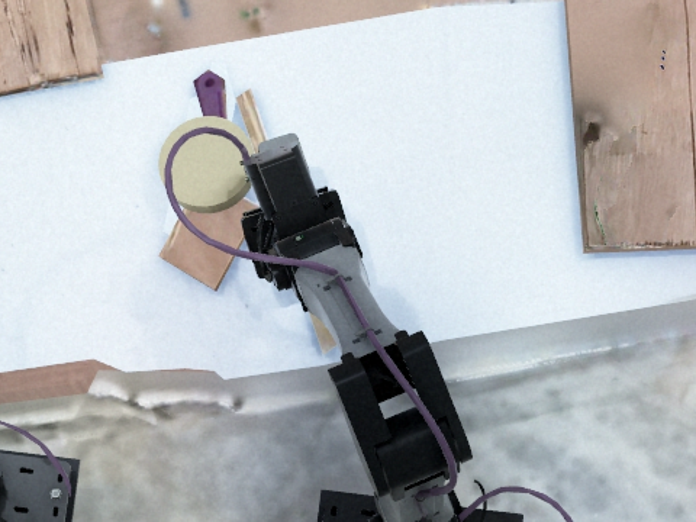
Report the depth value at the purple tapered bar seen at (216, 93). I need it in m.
2.82 meters
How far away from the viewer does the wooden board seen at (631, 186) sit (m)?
2.81 meters
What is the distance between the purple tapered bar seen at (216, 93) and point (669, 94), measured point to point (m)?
0.47 meters
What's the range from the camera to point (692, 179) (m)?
2.81 meters
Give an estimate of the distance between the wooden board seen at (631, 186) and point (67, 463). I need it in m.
0.65 meters
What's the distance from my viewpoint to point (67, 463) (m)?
2.73 meters
